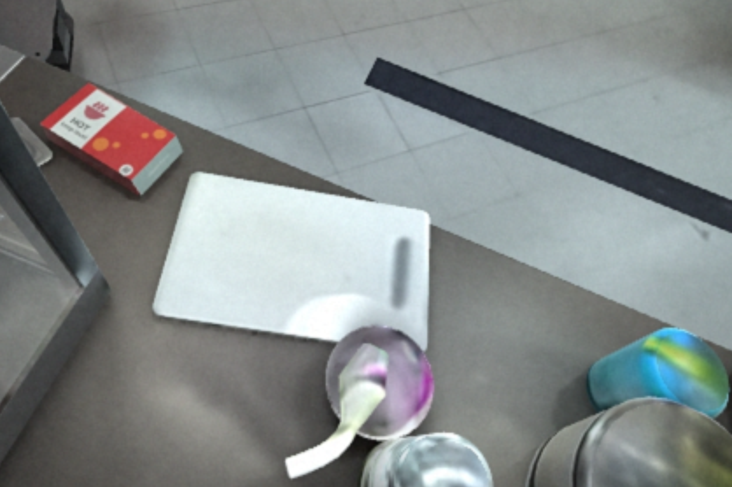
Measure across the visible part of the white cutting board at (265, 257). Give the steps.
Real span ≈ 41.3 cm
Endpoints: (170, 243), (428, 281)
Span in the image = √((428 − 170)² + (281 − 243)²) = 261 px
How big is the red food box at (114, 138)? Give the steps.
Real span ≈ 19.3 cm
Endpoints: (61, 105), (164, 169)
Span in the image = √((164 − 61)² + (169 − 105)²) = 121 px
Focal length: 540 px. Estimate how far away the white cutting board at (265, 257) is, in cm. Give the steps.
Depth = focal length × real span / span in the image = 540 × 41.3 / 261 = 85.4 cm
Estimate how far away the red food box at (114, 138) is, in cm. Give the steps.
Depth = focal length × real span / span in the image = 540 × 19.3 / 121 = 86.1 cm
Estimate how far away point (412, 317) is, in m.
0.84
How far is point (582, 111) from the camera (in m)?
2.24
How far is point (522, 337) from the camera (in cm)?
86.6
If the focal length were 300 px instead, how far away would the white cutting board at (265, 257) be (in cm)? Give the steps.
Depth = focal length × real span / span in the image = 300 × 41.3 / 261 = 47.5 cm
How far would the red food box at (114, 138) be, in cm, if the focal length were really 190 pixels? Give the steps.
Depth = focal length × real span / span in the image = 190 × 19.3 / 121 = 30.3 cm
